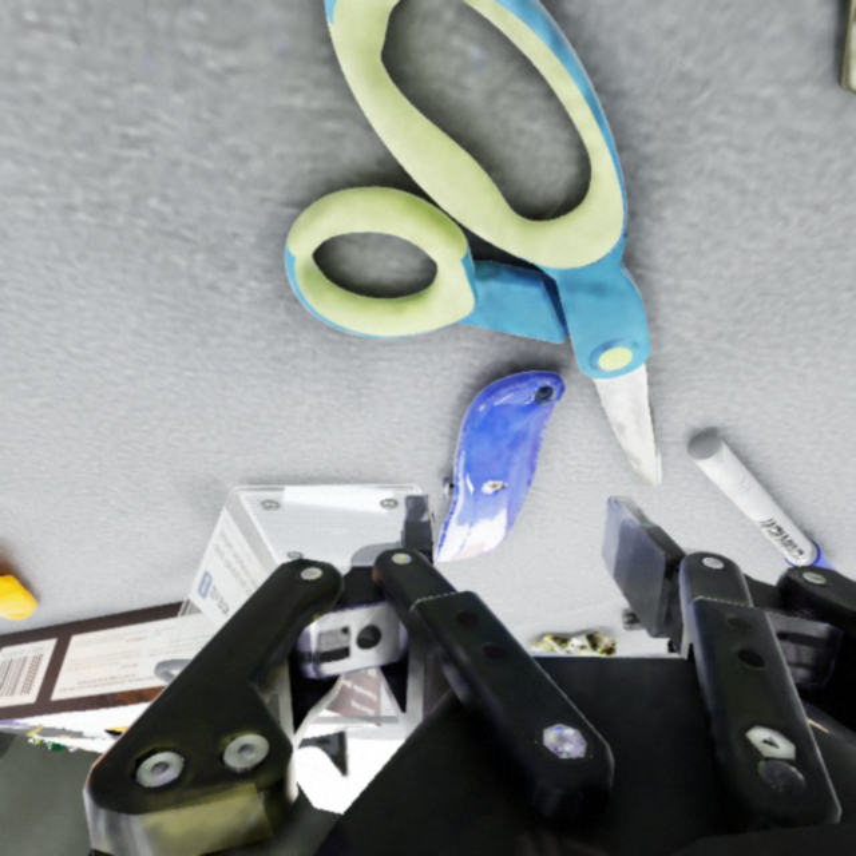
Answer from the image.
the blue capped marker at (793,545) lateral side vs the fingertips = right
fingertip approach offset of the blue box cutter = 5.3 cm
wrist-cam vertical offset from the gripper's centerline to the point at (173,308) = up by 6.2 cm
